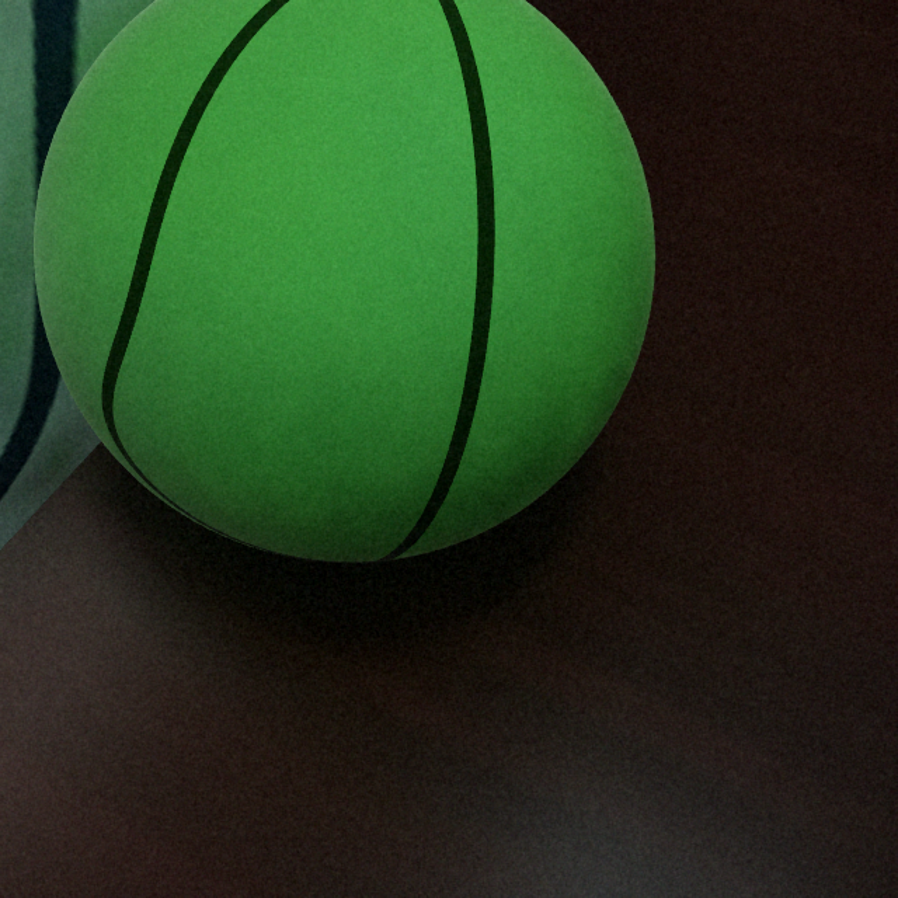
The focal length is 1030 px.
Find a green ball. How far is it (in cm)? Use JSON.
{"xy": [319, 265], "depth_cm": 16.9}
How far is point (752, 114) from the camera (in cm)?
36.1
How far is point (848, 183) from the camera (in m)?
0.341
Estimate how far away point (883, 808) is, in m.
0.230
